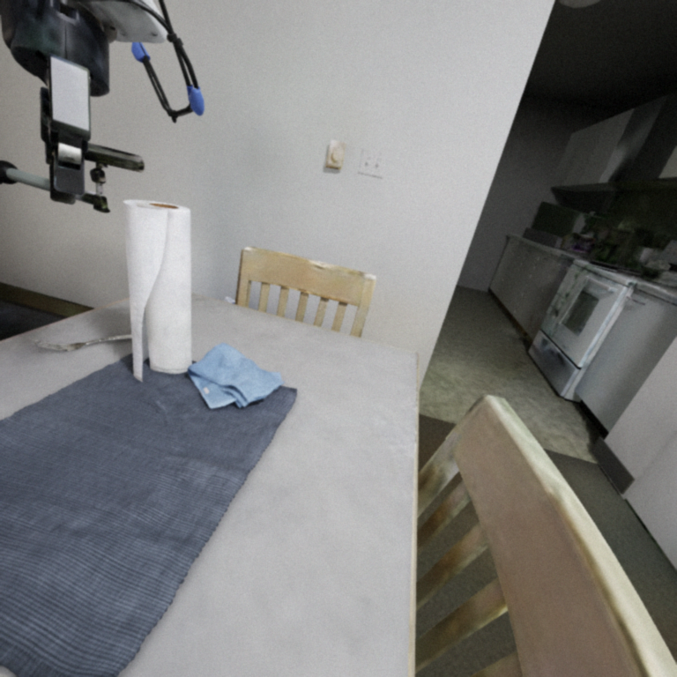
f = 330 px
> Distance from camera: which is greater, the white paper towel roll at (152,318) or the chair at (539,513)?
The white paper towel roll is farther.
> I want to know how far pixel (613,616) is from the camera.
23.1cm from the camera.
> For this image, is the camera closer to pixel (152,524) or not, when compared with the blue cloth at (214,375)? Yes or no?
yes
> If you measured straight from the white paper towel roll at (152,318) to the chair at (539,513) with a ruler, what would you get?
About 58.3cm.
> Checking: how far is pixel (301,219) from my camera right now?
162.1cm, roughly.
